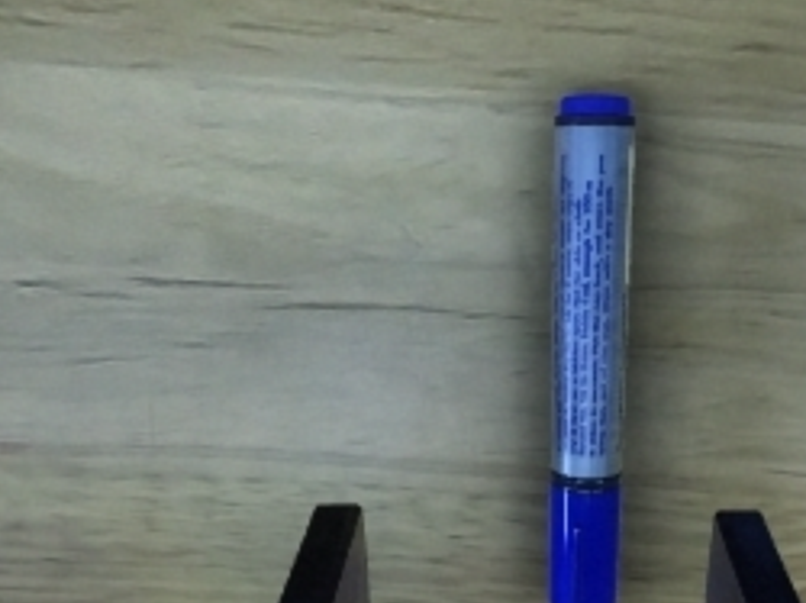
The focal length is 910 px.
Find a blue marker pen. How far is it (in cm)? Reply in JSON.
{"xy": [578, 166], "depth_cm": 20.4}
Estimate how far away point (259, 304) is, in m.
0.23
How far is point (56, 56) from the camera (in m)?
0.22
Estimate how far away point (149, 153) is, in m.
0.22
